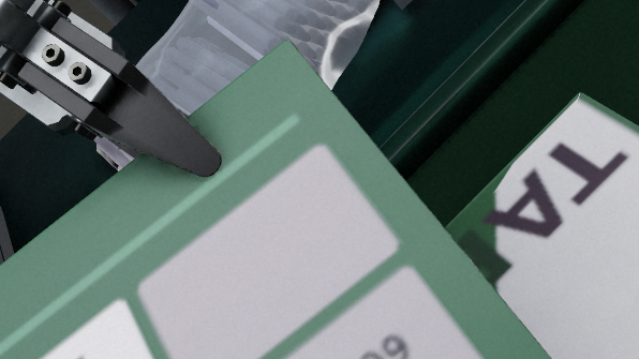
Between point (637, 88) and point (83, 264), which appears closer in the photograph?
point (83, 264)

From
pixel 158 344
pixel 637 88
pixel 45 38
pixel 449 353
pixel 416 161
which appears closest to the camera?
pixel 449 353

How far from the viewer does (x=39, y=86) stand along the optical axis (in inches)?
9.76

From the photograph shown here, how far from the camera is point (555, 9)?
0.379 meters

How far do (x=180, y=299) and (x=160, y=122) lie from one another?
0.048 meters

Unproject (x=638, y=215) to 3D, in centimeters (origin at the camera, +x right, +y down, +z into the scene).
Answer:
(9.6, 1.1, 27.9)

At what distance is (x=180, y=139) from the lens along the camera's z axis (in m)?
0.244

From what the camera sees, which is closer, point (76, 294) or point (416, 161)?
point (76, 294)

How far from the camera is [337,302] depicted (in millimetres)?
216

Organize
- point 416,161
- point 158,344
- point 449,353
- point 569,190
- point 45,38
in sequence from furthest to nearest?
point 416,161, point 569,190, point 45,38, point 158,344, point 449,353

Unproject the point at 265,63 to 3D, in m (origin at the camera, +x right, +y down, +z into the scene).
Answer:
(-0.015, -0.031, 0.251)

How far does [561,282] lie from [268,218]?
10.1cm

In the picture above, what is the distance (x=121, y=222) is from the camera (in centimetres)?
24.7

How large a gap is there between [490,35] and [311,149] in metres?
0.174

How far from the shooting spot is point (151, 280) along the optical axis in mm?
236

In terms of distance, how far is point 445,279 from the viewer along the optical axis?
0.687 feet

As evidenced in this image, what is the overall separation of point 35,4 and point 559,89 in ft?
0.676

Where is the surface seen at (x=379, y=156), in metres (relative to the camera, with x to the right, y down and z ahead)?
(0.015, -0.006, 0.228)

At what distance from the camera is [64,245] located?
0.821 feet

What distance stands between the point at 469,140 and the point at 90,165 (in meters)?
0.252

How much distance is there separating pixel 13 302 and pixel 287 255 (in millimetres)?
80

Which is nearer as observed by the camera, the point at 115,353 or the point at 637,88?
the point at 115,353

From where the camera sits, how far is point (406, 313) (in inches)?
8.24
